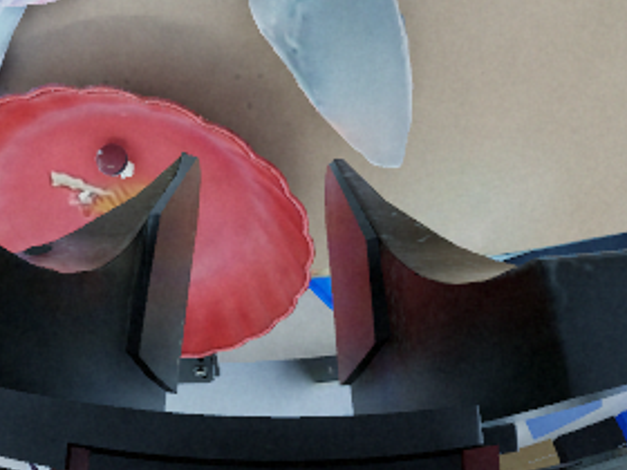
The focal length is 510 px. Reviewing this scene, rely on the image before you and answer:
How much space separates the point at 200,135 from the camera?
0.294 meters

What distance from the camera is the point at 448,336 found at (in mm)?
61

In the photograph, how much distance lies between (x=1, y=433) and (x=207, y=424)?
0.57 inches

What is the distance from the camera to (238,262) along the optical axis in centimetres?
37.5

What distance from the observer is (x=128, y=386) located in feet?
0.283

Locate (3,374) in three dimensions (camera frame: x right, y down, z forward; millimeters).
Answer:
(-28, 14, 40)

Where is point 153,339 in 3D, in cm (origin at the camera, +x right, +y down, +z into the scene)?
(-3.0, 2.1, 9.5)

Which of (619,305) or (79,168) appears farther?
(79,168)

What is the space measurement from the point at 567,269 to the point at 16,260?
4.8 cm

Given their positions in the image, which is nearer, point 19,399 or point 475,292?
point 19,399

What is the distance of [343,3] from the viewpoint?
0.190m

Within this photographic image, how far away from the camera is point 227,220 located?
0.356m

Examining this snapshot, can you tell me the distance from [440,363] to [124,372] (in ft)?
0.173

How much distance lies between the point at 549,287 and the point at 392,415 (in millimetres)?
16

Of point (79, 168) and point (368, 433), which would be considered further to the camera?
point (79, 168)

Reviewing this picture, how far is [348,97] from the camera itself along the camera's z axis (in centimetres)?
22.9

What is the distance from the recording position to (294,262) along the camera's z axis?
33.2cm
